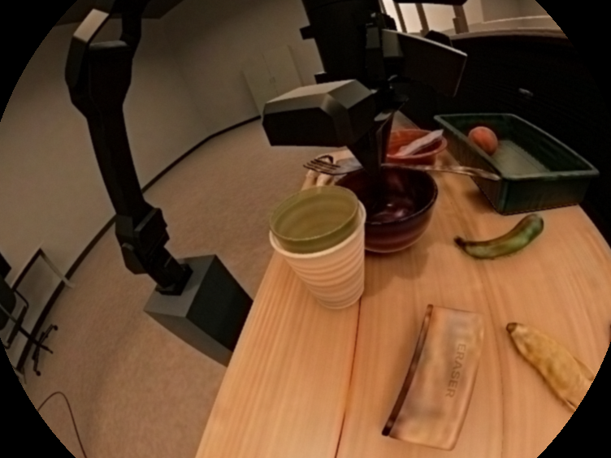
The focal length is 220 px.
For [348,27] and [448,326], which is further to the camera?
[448,326]

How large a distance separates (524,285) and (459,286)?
90 mm

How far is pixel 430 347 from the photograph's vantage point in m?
0.14

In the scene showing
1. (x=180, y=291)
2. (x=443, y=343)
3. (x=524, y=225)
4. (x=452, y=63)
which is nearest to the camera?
(x=452, y=63)

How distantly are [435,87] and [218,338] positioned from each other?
0.46 m

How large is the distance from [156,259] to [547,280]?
0.56 metres

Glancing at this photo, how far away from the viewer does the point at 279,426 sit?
0.15m

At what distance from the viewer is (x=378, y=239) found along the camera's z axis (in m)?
0.23

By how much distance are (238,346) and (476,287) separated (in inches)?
11.36

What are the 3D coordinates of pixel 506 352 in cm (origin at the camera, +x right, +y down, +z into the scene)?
(19.4, 11.9, 12.9)

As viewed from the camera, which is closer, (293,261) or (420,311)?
(293,261)

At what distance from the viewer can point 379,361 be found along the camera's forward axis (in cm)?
18.0

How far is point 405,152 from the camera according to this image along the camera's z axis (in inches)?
16.14

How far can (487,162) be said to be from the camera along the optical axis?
0.24 m

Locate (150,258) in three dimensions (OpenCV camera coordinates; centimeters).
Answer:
(-25.7, 4.9, 30.8)

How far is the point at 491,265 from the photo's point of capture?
205 millimetres

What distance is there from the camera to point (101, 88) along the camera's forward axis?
131 millimetres
